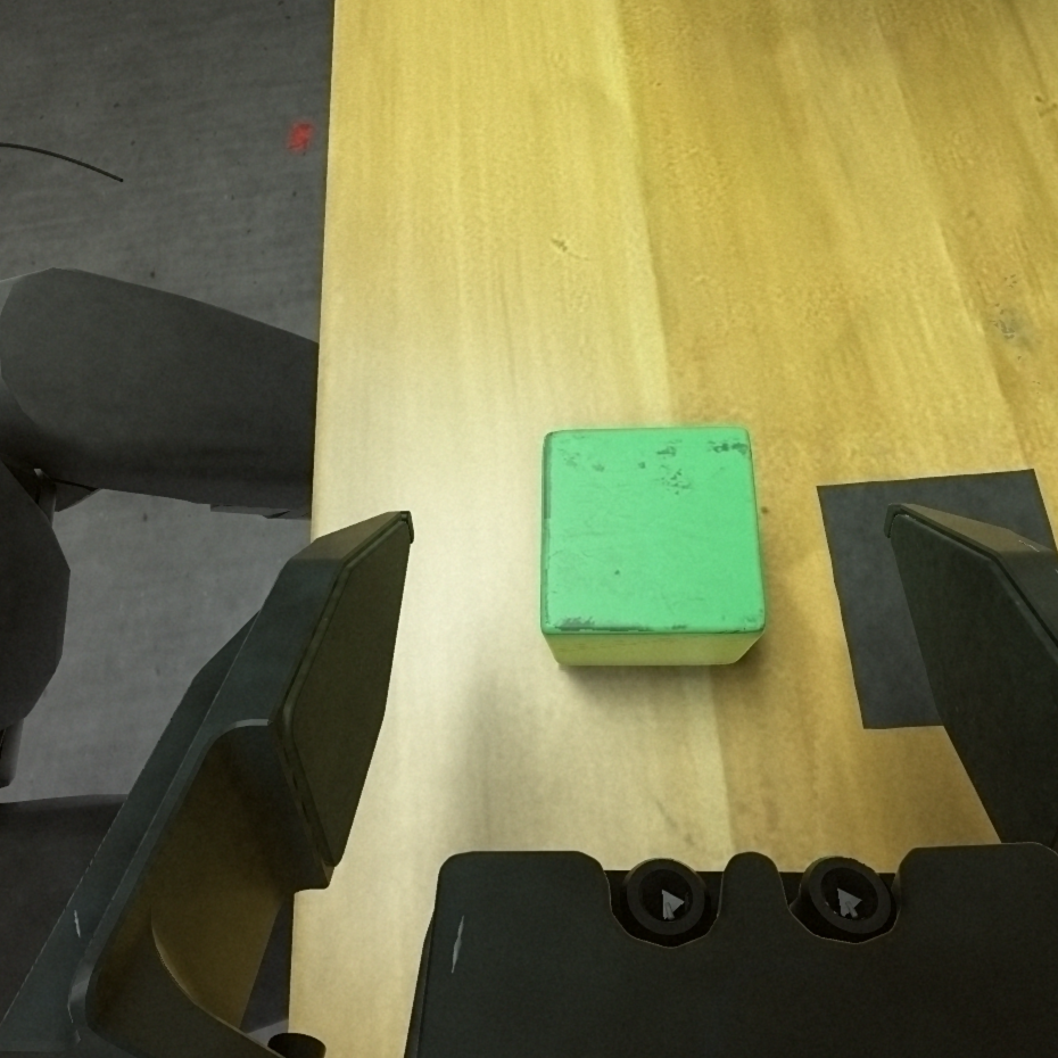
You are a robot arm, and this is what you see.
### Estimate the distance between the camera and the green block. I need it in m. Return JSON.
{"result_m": 0.141}

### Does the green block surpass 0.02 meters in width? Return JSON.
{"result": true}

